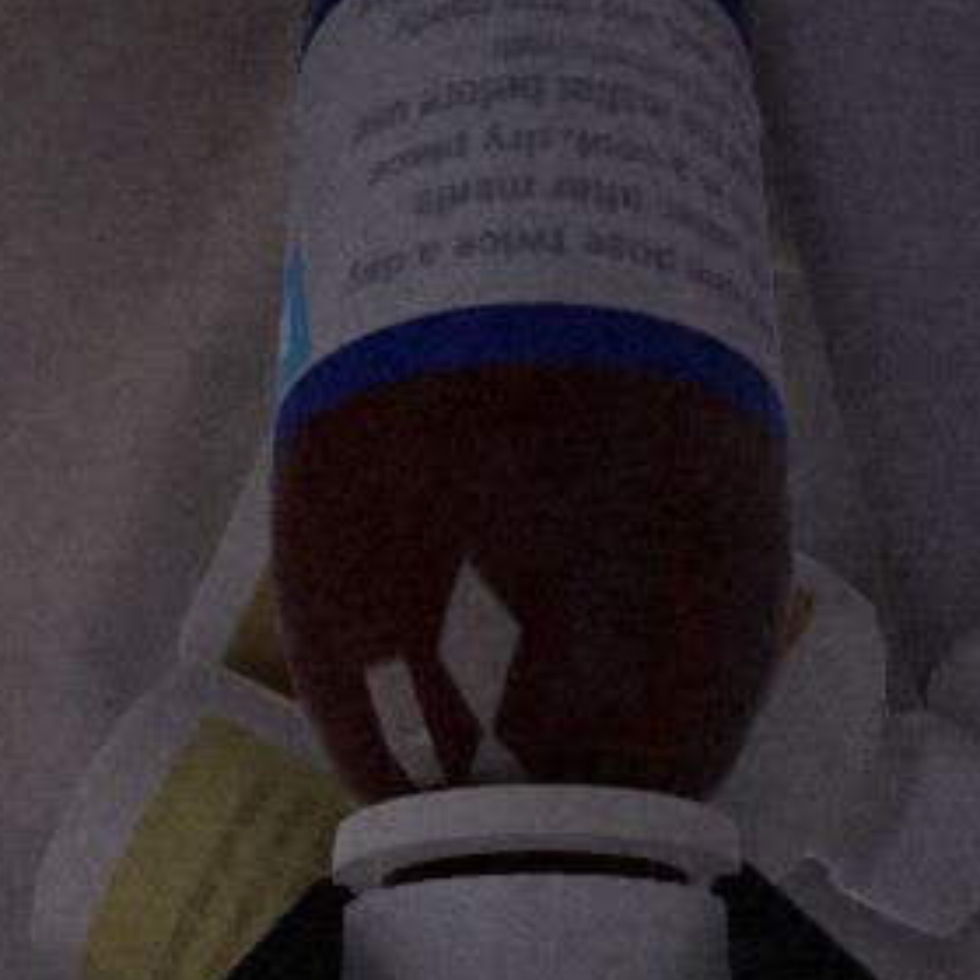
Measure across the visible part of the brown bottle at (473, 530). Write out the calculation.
Real size ~ 4.1 cm
Opposite edges: (269, 530), (793, 530)
Size in pixels = 793 - 269 = 524 px
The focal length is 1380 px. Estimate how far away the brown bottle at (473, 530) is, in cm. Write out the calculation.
Distance = focal length * real size / size in pixels = 1380 * 4.1 / 524 = 10.8 cm
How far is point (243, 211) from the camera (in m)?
0.181
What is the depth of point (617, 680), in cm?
9.8
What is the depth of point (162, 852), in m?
0.140
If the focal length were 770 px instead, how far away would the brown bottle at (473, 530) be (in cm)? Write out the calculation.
Distance = focal length * real size / size in pixels = 770 * 4.1 / 524 = 6.0 cm
